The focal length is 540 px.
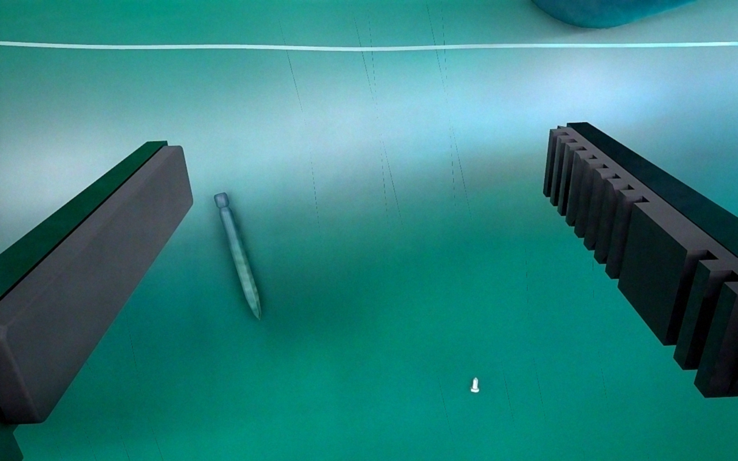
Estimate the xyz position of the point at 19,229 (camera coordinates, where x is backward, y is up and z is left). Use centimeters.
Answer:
(-19.4, 0.1, 12.5)

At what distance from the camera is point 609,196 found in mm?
72

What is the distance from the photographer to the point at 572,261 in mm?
202

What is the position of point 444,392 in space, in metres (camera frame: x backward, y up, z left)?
(-0.210, -0.063, -0.029)

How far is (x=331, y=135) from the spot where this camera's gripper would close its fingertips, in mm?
96

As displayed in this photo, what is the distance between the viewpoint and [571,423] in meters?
0.214

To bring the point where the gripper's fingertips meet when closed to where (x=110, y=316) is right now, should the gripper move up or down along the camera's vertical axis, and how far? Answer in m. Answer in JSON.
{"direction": "down", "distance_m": 0.022}

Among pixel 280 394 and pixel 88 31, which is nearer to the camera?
pixel 88 31

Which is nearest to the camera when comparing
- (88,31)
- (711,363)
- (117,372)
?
(711,363)

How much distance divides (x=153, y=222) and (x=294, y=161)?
11.3 cm

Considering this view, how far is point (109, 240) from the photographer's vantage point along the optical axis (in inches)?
2.66

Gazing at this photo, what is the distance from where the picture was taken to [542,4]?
17.9cm

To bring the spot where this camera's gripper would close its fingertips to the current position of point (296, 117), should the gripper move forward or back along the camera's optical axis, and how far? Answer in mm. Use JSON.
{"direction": "forward", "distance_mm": 91}

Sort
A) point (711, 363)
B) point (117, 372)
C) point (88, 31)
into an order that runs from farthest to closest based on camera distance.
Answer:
point (117, 372) → point (88, 31) → point (711, 363)

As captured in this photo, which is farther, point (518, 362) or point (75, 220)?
point (518, 362)

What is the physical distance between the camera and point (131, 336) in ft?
0.665

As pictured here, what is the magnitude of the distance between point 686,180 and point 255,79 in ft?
0.521

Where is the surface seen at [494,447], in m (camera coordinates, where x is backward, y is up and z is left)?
(-0.215, -0.086, -0.050)

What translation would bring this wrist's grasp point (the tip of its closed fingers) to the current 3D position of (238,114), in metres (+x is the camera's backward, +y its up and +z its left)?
(-0.090, 0.029, 0.045)

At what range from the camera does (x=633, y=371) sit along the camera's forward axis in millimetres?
211

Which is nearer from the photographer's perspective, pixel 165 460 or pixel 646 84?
pixel 646 84

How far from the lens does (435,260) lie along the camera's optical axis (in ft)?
0.657

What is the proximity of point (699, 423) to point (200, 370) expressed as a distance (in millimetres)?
197

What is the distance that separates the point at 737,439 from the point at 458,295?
130 millimetres

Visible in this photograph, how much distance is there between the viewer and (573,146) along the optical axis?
8.5cm

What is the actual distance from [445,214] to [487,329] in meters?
0.047

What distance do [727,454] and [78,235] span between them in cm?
25.3
